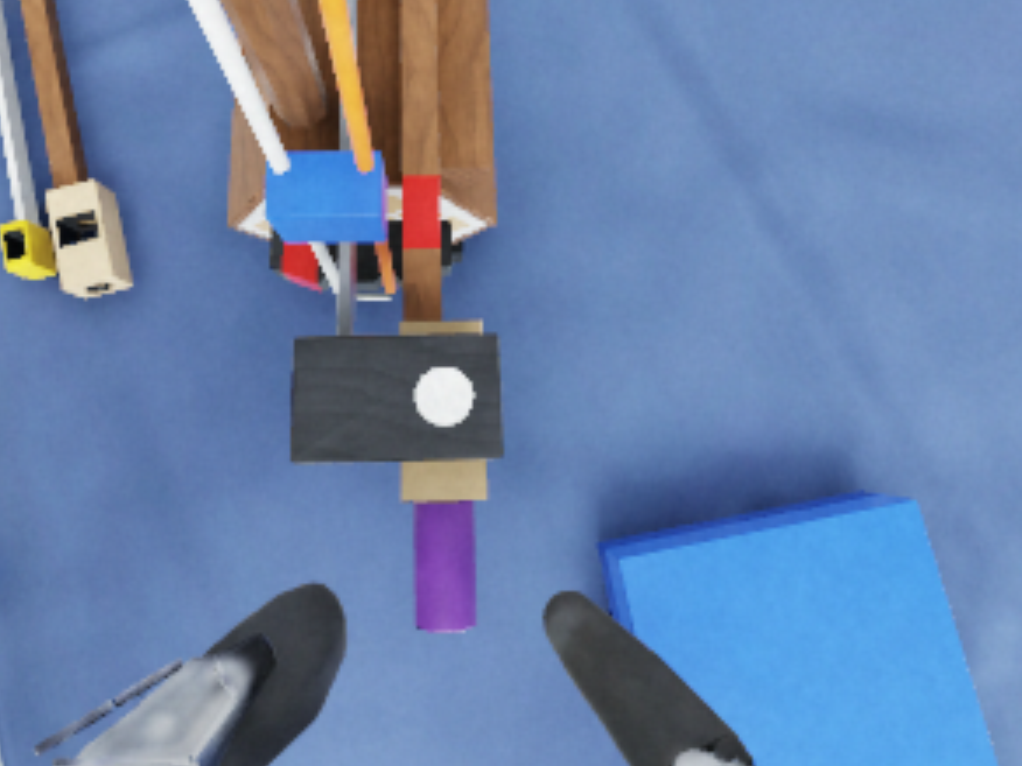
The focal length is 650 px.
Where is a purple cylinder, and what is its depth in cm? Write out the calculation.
Pixel: (442, 519)
Opposite edges: (444, 500), (444, 632)
Span in pixels = 632 − 500 = 132 px
Actual span ≈ 2.6 cm
Depth = focal length × actual span ÷ span in pixels = 650 × 2.6 ÷ 132 = 12.8 cm
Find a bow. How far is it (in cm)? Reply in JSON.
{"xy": [71, 211], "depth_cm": 23.3}
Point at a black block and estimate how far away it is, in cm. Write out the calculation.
Pixel: (442, 372)
Opposite edges: (290, 400), (499, 395)
Span in pixels = √((499 − 290)² + (400 − 395)²) = 209 px
Actual span ≈ 4.0 cm
Depth = focal length × actual span ÷ span in pixels = 650 × 4.0 ÷ 209 = 12.4 cm
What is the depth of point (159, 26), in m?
0.266
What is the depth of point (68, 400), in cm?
23.6
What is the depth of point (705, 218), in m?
0.257
